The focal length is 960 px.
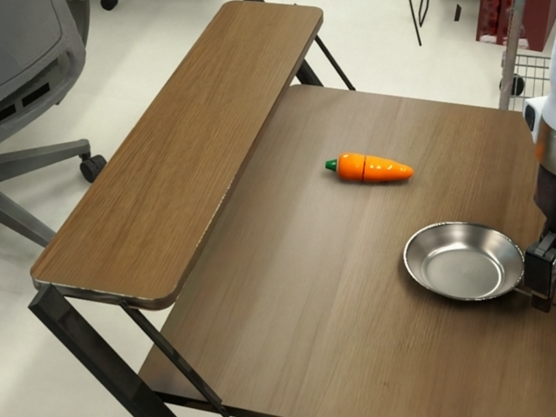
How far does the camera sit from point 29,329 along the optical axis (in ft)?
6.65

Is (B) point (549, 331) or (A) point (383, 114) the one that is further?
(A) point (383, 114)

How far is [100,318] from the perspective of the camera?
2051 millimetres

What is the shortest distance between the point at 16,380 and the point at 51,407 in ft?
0.36

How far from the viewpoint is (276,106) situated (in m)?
1.17

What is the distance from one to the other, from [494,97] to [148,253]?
196.2cm

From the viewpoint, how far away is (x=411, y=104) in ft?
4.59

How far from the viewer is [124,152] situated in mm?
1090

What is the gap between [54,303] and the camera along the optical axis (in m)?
0.90

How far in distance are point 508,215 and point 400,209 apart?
13.3 centimetres

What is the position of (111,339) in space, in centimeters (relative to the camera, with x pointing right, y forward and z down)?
(-34.9, 199.8, 27.5)

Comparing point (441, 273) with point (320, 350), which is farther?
point (441, 273)

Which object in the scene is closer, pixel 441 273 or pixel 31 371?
pixel 441 273

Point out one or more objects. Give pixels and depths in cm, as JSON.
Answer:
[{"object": "silver steel pan", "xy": [454, 263], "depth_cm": 111.6}, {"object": "orange toy carrot", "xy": [352, 168], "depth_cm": 123.0}]

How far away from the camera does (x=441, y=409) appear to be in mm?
945

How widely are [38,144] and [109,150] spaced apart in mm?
201

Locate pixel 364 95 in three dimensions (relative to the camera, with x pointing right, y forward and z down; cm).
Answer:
(12.9, 142.0, -16.8)

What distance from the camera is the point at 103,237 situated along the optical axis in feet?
3.18
